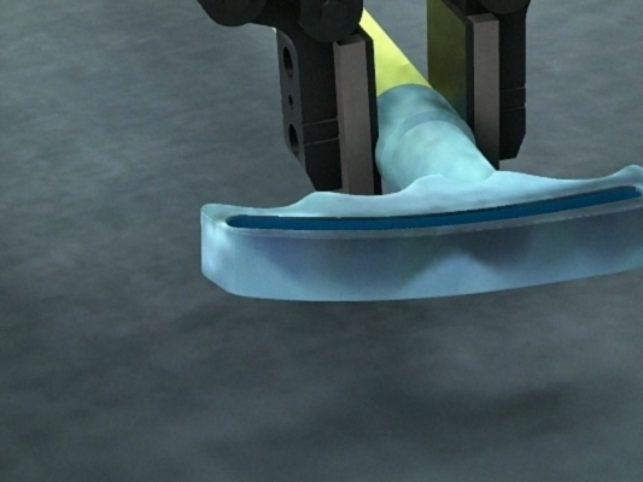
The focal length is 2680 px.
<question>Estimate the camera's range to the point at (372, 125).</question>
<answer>Approximately 502mm.</answer>
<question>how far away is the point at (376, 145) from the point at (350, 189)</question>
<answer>Best guess: 10mm.</answer>
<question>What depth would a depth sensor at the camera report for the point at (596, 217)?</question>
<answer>Depth: 468mm.</answer>
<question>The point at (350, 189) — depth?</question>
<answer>The depth is 507mm.</answer>
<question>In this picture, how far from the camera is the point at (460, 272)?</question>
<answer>It's roughly 464mm from the lens.</answer>
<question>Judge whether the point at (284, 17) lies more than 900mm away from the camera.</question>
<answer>No</answer>
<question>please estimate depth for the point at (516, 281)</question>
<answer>It's about 468mm away.</answer>
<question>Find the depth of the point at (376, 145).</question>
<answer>It's about 504mm away.</answer>
